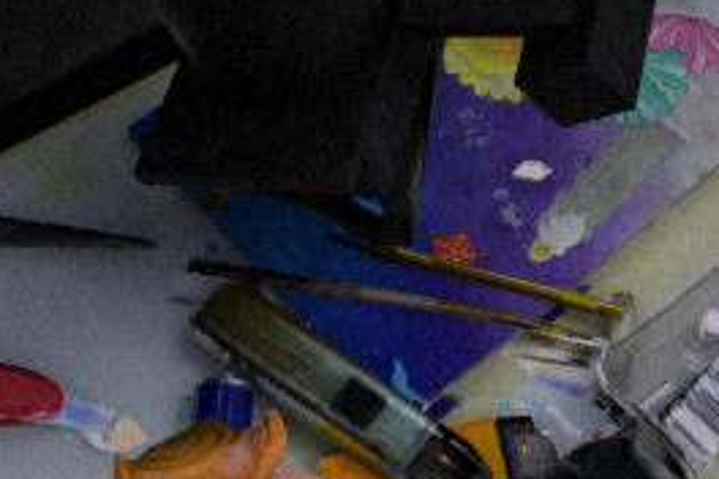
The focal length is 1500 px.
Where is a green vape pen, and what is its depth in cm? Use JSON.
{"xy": [401, 461], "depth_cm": 48.5}
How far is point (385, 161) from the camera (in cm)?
41.8
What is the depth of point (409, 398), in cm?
51.4
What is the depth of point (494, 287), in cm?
53.7
